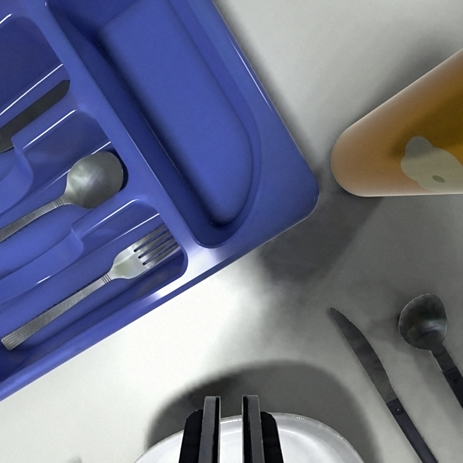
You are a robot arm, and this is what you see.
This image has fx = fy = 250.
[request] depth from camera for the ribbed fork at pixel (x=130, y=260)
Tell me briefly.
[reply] It's 21.0 cm away.
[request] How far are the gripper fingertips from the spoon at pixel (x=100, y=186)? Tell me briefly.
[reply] 18.7 cm in a straight line.
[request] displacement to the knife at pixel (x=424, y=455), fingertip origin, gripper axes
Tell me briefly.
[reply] It's 17.2 cm right, 13.9 cm down and 8.4 cm forward.
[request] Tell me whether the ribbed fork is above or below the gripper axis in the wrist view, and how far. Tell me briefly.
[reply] 3.5 cm up in the wrist view.
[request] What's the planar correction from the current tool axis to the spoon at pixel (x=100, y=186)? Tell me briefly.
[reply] Go 10.9 cm left and 9.7 cm up.
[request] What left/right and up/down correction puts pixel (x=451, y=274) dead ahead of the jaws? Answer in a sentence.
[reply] Move 18.1 cm right and 2.6 cm up to align with pixel (x=451, y=274).
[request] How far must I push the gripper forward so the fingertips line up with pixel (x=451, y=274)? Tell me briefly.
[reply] About 10.1 cm.
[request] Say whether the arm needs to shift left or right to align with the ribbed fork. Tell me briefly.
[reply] Hmm, left.
